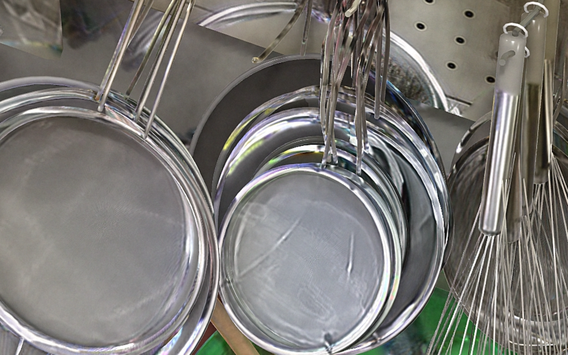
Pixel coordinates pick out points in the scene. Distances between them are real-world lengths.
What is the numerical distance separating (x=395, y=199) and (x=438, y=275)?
0.192 ft

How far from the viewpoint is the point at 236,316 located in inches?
44.52

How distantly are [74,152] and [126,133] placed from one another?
61 mm

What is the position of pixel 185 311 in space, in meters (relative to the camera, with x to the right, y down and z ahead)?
(-0.066, 0.090, 1.124)

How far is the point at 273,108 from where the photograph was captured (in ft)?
3.760

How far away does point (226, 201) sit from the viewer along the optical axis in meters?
1.166

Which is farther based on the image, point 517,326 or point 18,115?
point 517,326

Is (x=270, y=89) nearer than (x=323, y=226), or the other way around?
(x=323, y=226)

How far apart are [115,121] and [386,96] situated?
0.207 metres

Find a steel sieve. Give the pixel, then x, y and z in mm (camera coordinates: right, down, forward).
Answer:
(329, 266), at (30, 60, 1128)

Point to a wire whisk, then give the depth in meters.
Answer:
(541,165), 1.099 meters

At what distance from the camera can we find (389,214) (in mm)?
1087

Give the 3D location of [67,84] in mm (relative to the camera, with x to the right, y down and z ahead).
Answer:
(-146, -63, 1133)

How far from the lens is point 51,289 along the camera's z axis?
46.40 inches

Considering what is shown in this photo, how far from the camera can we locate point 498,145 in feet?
3.406

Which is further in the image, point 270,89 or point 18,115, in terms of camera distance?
point 270,89

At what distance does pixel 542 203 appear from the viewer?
111.4 cm

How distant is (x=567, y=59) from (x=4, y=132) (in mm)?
376

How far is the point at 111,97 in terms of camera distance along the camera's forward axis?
1128mm
